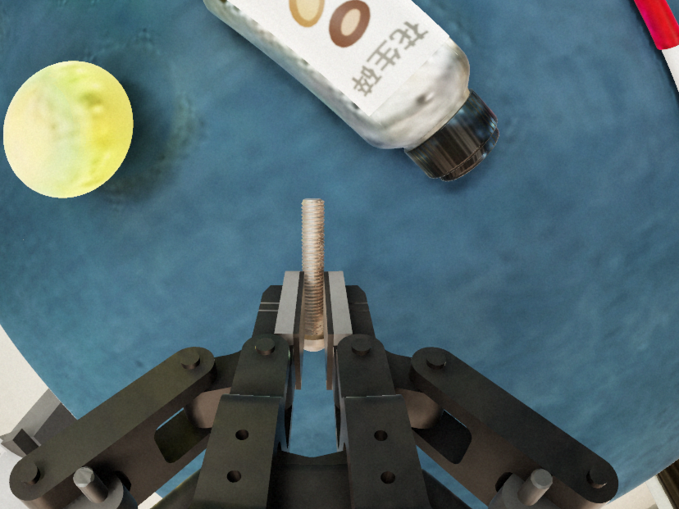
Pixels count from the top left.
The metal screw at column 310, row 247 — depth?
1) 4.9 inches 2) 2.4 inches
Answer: 1
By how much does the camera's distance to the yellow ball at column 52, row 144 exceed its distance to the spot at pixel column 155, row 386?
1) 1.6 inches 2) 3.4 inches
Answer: 1
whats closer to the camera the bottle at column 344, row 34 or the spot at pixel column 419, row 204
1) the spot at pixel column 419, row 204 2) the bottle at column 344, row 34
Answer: 2
